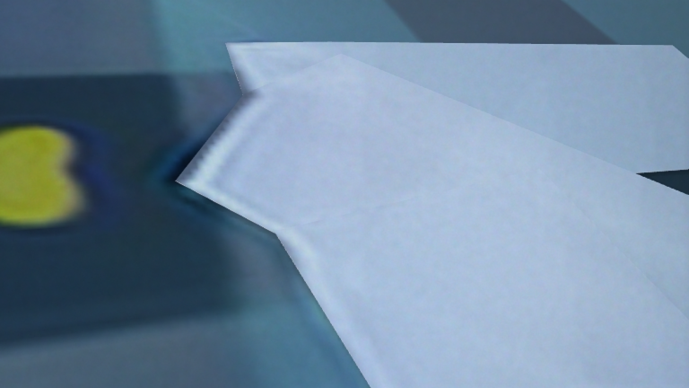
[request] The paper offcut at (x=388, y=127) or the spot at (x=635, y=346): which one is nearer the camera?
[reply] the spot at (x=635, y=346)
[request] distance from camera to the spot at (x=476, y=267) (millimeters)?
[reply] about 189 millimetres
[request] Taking depth into account, what's the distance between the spot at (x=535, y=101) and the paper offcut at (x=388, y=127) (millimeters)?
[reply] about 68 millimetres
[request] i need the depth for the spot at (x=233, y=162)
I need it in millimeters.
[reply] about 205 millimetres
[request] quick q: the spot at (x=276, y=66) farther from cam than the spot at (x=373, y=386)? Return a boolean.
[reply] true
